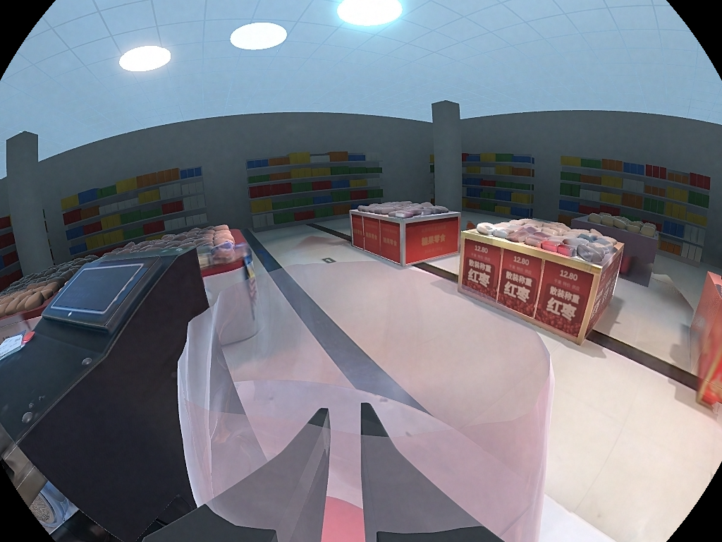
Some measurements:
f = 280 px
depth to the surface at column 118, row 261 ... 19.9cm
d(the translucent bag at column 459, row 410, the surface at column 115, row 294) ... 23.6cm
estimated depth of the translucent bag at column 459, row 410 ... 6.2cm
the surface at column 109, row 465 camera range ... 9.7cm
the surface at column 561, row 399 distance from viewpoint ... 132.5cm
the surface at column 115, row 294 z-depth ... 15.8cm
sensor-to-surface at column 75, row 276 distance ... 18.6cm
